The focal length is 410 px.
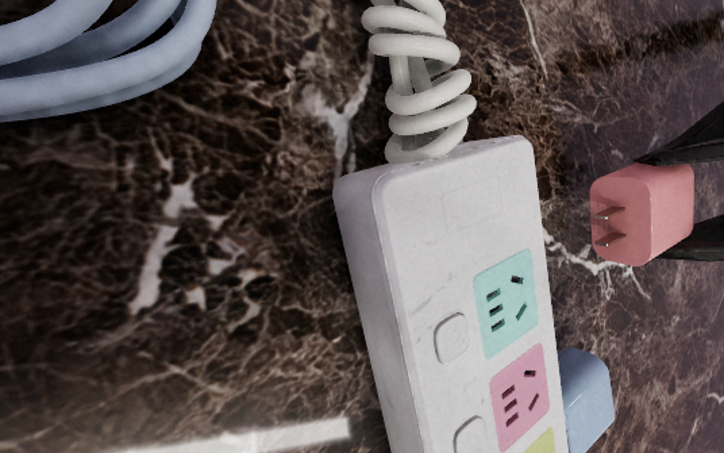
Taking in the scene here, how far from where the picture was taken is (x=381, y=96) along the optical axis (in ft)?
0.503

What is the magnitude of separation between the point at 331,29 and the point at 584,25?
0.537 feet

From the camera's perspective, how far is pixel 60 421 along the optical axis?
0.109 meters

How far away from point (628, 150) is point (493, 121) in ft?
0.439

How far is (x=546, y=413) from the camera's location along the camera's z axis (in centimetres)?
17.5

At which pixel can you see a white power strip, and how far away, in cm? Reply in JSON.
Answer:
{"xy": [449, 395], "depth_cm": 14.2}

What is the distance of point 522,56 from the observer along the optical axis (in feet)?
0.639

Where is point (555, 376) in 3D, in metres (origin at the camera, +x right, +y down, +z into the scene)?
(0.086, 0.066, 0.177)

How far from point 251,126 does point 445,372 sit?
0.104 metres

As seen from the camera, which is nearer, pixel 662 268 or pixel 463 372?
pixel 463 372

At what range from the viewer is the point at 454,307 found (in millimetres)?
140

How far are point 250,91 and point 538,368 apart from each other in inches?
6.11

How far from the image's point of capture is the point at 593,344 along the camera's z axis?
25.3 cm

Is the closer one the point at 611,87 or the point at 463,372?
the point at 463,372

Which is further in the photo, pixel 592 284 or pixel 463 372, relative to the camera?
pixel 592 284

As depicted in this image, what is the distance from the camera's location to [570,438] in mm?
191

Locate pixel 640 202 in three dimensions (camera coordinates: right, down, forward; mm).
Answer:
(123, -11, 174)

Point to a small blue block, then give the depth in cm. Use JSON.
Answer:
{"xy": [590, 391], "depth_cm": 19.9}

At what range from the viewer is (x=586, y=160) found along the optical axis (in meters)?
0.233

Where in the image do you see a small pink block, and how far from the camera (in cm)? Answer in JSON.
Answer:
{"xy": [631, 200], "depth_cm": 17.7}
